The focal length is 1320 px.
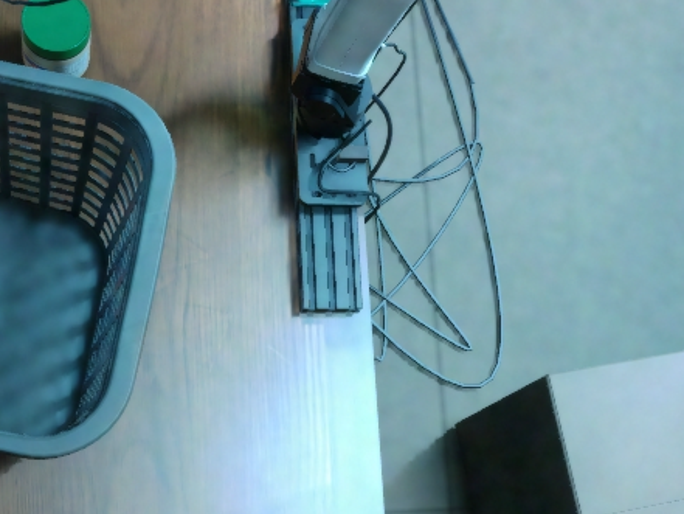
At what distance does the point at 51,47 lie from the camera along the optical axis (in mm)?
1253

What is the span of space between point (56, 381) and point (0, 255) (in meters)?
0.132

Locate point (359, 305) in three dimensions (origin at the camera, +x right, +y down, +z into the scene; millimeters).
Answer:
(17, 48, 1315)

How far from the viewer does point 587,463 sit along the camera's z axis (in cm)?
167.7

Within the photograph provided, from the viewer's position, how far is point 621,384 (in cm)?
171.6

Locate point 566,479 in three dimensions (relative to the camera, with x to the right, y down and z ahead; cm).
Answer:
(28.8, 28.4, 168.0)

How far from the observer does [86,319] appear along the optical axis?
49.11 inches

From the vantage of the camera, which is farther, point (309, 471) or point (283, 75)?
point (283, 75)

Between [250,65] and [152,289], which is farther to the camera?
[250,65]

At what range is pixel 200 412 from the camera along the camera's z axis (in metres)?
1.274

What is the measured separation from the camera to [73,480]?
1.231m

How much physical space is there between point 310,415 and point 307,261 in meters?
0.154

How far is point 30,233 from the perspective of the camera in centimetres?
126.0

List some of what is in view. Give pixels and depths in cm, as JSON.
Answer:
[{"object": "gray plastic basket", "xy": [19, 373], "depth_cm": 122.1}]

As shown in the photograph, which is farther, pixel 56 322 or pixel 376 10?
pixel 56 322

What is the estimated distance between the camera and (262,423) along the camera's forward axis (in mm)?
1283

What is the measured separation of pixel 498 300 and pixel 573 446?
0.505 metres

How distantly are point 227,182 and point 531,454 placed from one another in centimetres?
67.5
